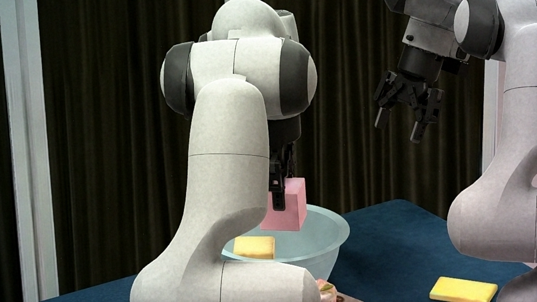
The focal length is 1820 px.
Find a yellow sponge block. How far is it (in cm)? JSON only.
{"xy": [462, 288], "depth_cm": 320.0}
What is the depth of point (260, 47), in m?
2.537
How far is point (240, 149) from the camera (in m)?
2.429
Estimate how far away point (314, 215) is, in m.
3.312
